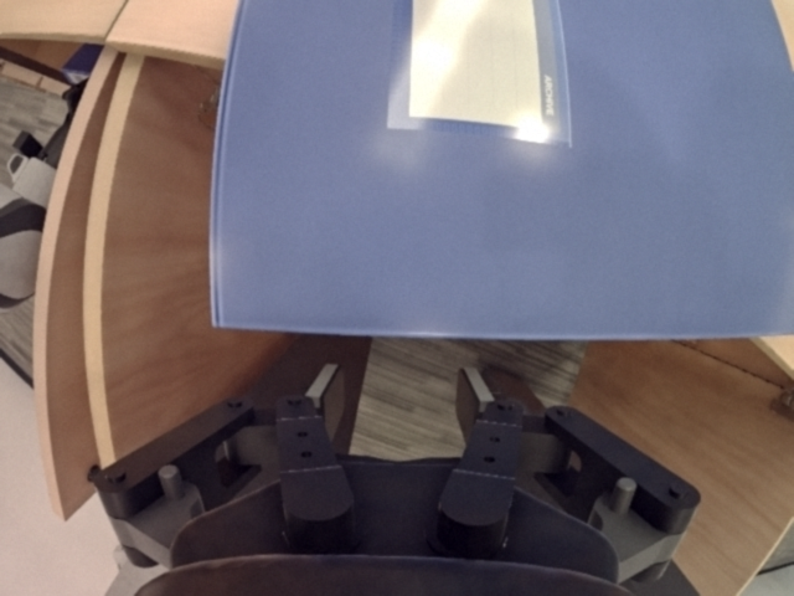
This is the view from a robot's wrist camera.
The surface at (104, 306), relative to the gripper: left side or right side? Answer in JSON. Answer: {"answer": "left"}
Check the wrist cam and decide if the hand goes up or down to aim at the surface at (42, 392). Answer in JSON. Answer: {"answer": "down"}
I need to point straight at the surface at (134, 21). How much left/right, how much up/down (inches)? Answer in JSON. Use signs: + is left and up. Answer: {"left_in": 6.1, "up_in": 7.9}
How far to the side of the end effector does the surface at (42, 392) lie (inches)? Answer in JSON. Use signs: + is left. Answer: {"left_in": 11.2}
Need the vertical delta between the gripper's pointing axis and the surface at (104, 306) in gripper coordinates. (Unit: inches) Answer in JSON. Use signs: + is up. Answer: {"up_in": 1.1}
